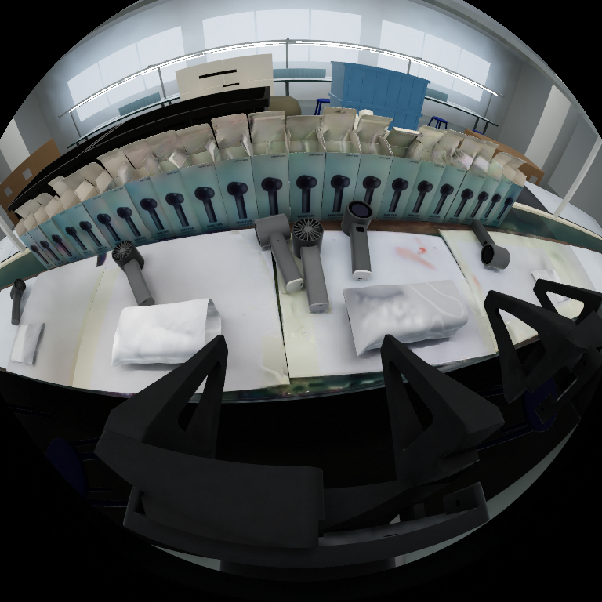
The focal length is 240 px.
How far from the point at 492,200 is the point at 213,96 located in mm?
994

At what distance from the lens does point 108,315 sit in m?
0.375

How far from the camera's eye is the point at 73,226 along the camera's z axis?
1.266ft

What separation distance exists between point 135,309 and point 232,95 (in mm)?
818

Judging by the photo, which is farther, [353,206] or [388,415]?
[388,415]

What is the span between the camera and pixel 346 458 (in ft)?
2.812

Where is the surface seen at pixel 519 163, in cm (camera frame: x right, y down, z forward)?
(65.1, -41.0, 39.6)

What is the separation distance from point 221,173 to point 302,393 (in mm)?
409

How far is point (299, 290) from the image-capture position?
1.336ft

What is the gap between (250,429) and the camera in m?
0.924

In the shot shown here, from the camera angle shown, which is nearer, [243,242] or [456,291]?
[456,291]

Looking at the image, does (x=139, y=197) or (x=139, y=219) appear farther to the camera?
(x=139, y=219)

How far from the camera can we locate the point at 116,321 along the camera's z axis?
1.207 ft

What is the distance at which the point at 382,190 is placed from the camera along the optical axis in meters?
0.457

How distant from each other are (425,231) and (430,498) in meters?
1.161

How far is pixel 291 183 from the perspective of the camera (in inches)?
16.86

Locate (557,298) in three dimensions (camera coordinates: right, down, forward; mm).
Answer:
(756, -8, 395)
